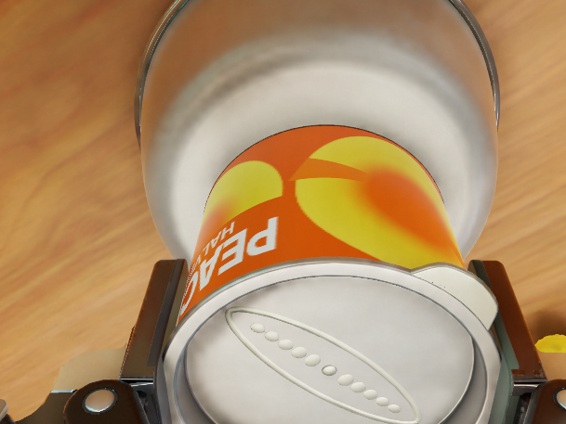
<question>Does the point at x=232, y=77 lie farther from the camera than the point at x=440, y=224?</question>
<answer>yes</answer>
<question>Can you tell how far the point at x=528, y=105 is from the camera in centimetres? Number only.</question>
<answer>21.1</answer>
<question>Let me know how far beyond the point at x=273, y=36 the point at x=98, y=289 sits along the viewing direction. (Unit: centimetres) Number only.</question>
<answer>10.1</answer>
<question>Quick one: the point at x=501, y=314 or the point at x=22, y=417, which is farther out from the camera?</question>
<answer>point at x=22, y=417</answer>
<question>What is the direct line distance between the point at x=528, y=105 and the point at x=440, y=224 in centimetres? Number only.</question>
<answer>9.6</answer>
